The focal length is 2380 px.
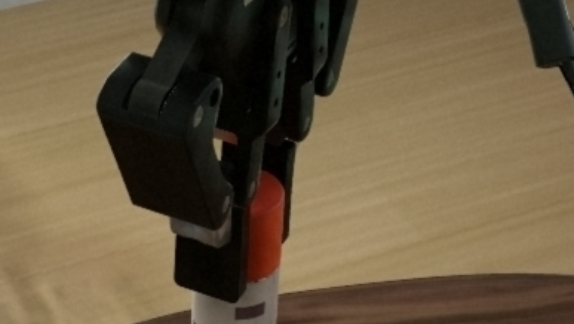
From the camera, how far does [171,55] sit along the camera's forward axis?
63.8 cm

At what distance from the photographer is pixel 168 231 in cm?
262.2

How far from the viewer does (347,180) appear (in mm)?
2720

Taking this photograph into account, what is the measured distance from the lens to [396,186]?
8.909 feet

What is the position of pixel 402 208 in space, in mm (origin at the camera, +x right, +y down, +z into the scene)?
(130, 53, 2681)

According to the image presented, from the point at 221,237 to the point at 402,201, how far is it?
6.571ft

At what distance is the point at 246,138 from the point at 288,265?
1.91 metres

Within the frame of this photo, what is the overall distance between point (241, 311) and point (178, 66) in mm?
118

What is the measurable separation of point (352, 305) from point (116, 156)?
223 mm

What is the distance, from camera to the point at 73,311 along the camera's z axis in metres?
2.50

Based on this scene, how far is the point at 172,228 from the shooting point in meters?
0.69

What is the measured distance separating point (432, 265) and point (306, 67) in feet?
6.27

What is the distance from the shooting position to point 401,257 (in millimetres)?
2605

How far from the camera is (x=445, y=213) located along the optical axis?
2678mm

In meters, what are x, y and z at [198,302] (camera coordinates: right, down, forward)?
(-0.028, 0.043, 0.735)

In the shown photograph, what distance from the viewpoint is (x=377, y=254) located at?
2.61 m

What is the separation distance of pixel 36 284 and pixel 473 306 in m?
1.70

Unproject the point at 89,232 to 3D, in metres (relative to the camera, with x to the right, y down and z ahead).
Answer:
(-0.217, 0.077, 2.612)
